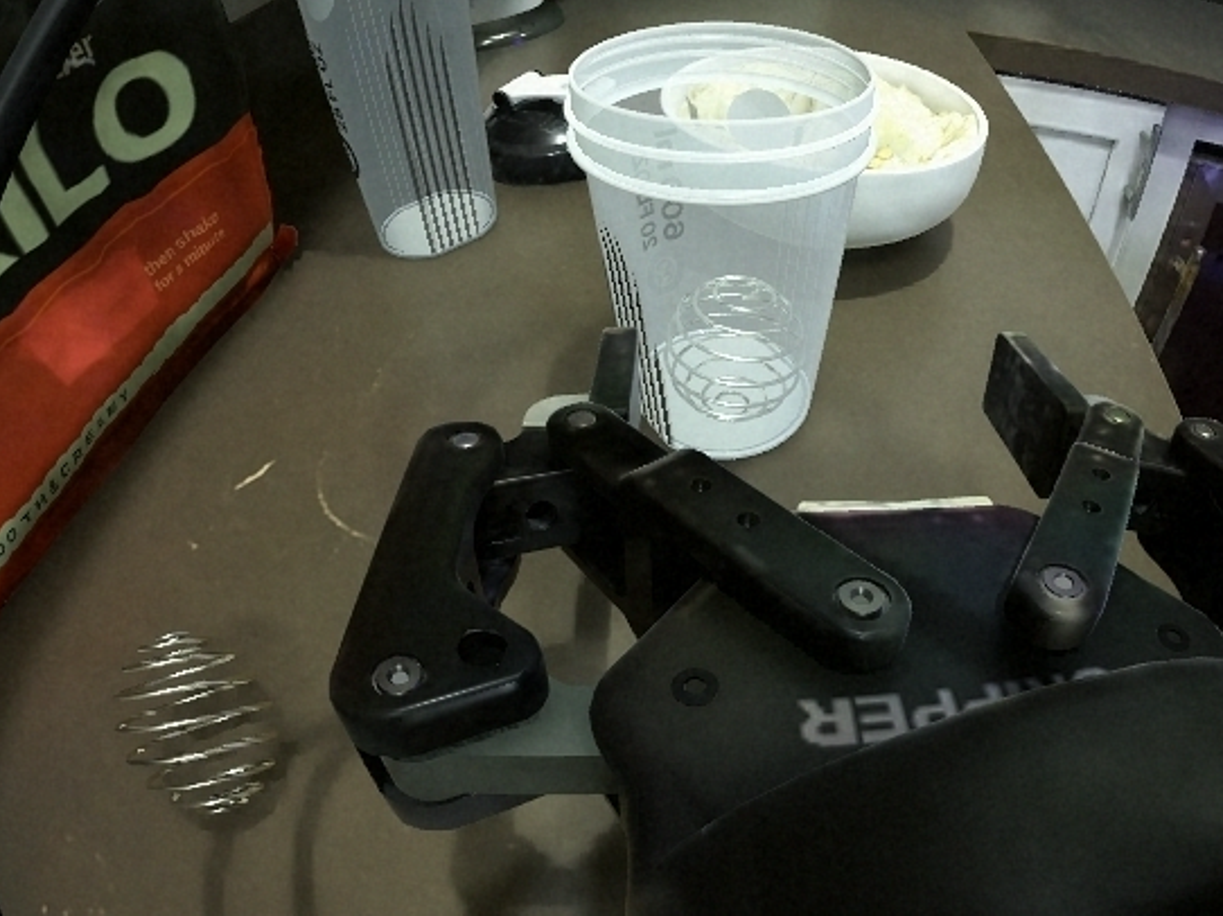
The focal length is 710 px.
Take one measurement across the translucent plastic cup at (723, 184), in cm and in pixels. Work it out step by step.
Real size ≈ 15.2 cm
Edge pixels: (723, 22), (723, 458)
Size in the image = 458 - 22 = 436 px
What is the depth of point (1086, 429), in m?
0.110
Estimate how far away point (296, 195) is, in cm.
43.3
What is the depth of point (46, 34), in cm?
4.5
